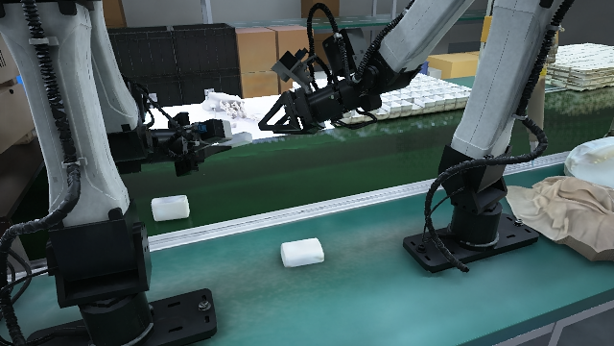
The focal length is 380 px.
- viewer distance to the spot at pixel column 95, row 40: 41 cm
- the spot at pixel column 59, row 343 distance to camera: 41 cm
- the spot at pixel column 564, row 189 rearward offset from the rectangular container @ column 292, row 252: 8 cm
- the spot at pixel column 413, row 116 vs the spot at pixel column 213, row 309 nearer camera: the spot at pixel column 213, row 309
